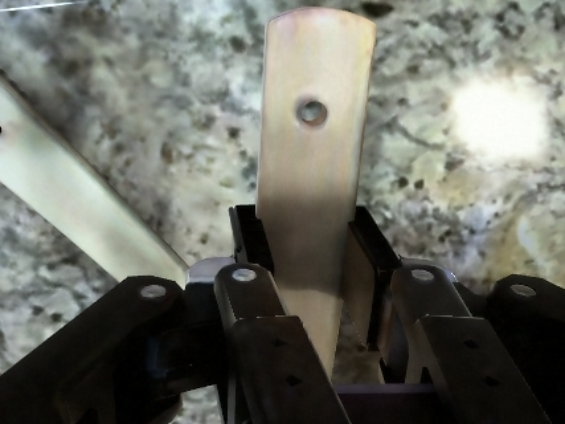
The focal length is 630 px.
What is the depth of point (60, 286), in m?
0.25
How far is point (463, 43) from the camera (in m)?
0.22
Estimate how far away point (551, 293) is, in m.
0.12
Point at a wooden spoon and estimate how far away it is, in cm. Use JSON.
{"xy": [294, 211], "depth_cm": 15.7}
